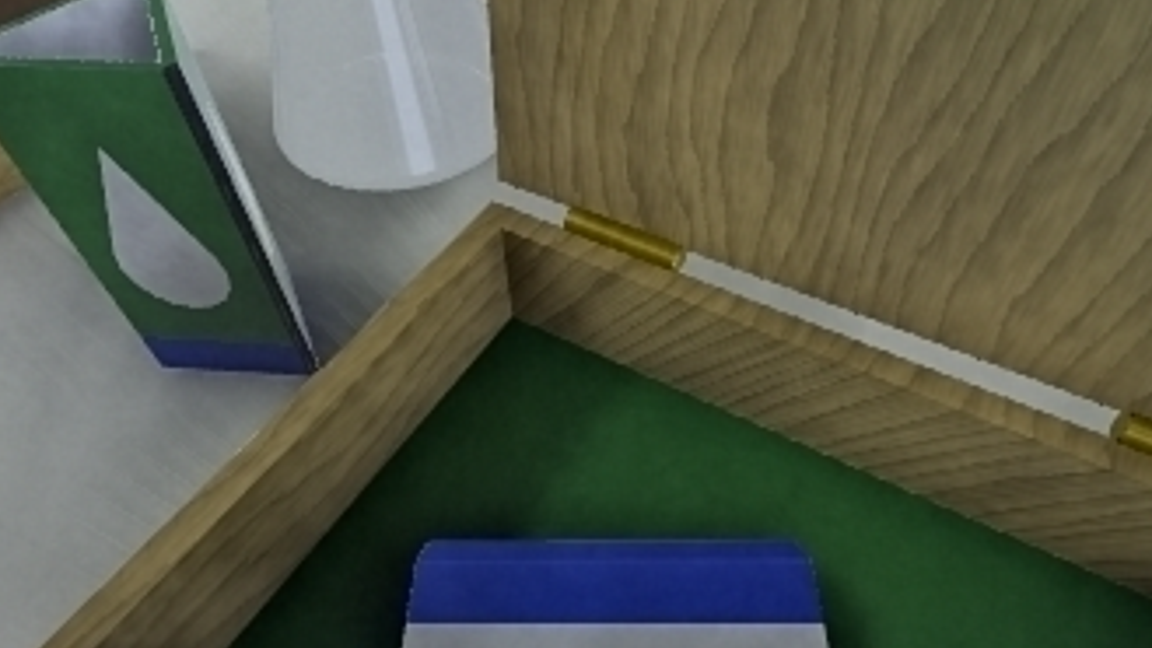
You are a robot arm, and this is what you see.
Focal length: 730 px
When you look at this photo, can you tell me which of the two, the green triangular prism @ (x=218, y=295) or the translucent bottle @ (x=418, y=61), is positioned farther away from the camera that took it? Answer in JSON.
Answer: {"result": "translucent bottle"}
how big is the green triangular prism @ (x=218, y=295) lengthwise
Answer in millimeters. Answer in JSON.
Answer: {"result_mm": 91}
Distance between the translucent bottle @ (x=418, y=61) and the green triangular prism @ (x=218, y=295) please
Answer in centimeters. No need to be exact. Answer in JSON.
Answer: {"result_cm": 10}
